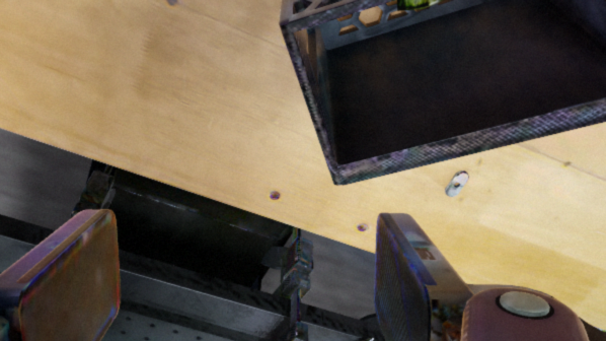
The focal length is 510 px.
(1) Could you tell me the side and height adjustment to line the gripper up with the spot at (473, 39)?
A) right by 11.0 cm, then down by 4.8 cm B) right by 11.0 cm, then up by 4.8 cm C) left by 11.0 cm, then up by 4.8 cm D) left by 11.0 cm, then down by 4.8 cm
Solution: B)
(2) In the image from the wrist camera, what shift lines the gripper up on the spot at (106, 105)?
A) right by 11.8 cm, then up by 0.5 cm B) left by 11.8 cm, then up by 0.5 cm
Solution: B)
(3) What's the sideways correction so the jaws line up with the slot nut?
A) left by 14.2 cm B) right by 14.2 cm
Solution: B)
(4) Please give the horizontal and the vertical move that line up the jaws with the spot at (331, 132).
A) left by 3.0 cm, then up by 0.5 cm B) right by 3.0 cm, then up by 0.5 cm
Solution: B)
(5) How far forward, along the gripper's axis, is the slot nut from the tips of the jaws?
A) 18.6 cm B) 28.1 cm
Solution: B)
(6) would 10 cm of forward travel leave the gripper short of the spot at (106, 105)
A) No B) Yes
Solution: B)
